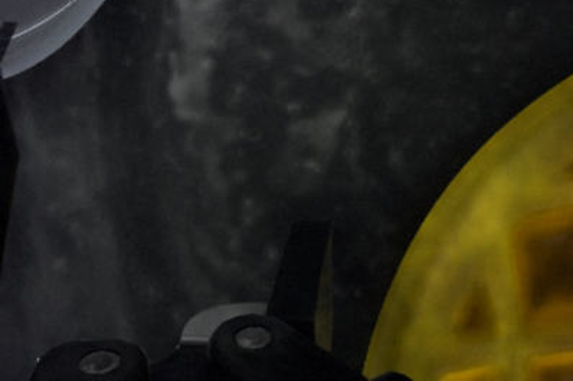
**I'm the arm. In my wrist camera, how far is point <550, 72> above or below where I'm pointing?**
1.1 inches up

**Which direction and how far sideways to align the fingertips with point <269, 209>?**
2.3 inches left

**Distance from the jaw tips to point <269, 209> along the approach axis?**
0.5 inches

**Quick check: fingertips to point <550, 72>, along the approach axis, how far?**
1.0 inches

